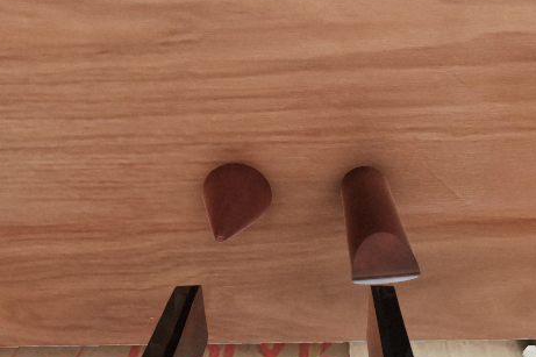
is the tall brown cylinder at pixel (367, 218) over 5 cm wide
No
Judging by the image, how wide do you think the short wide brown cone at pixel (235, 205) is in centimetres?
3.7
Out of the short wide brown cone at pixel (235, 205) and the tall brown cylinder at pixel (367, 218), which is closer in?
tall brown cylinder
